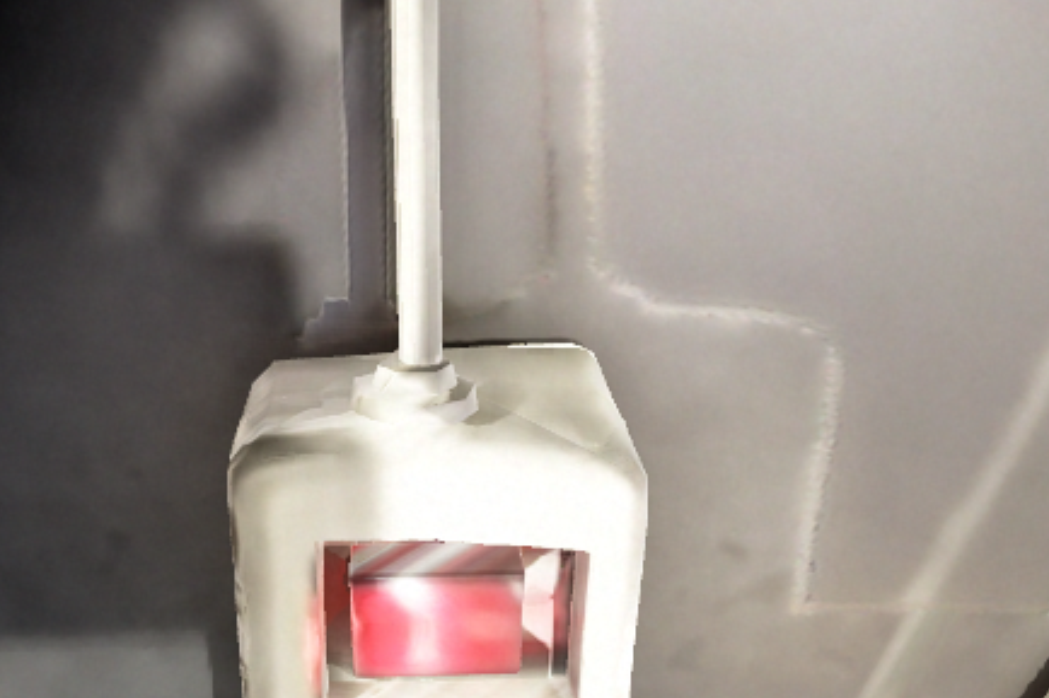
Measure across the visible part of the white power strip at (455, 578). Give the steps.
True size: about 5.4 cm
Edge pixels: (234, 578), (639, 578)
Apparent size = 639 - 234 = 405 px
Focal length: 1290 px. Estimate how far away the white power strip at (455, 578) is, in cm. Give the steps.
Depth = focal length * true size / apparent size = 1290 * 5.4 / 405 = 17.2 cm
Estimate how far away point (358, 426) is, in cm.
16.7
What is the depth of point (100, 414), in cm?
20.3
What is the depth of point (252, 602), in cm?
17.4
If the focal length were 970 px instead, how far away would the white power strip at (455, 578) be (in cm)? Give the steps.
Depth = focal length * true size / apparent size = 970 * 5.4 / 405 = 12.9 cm
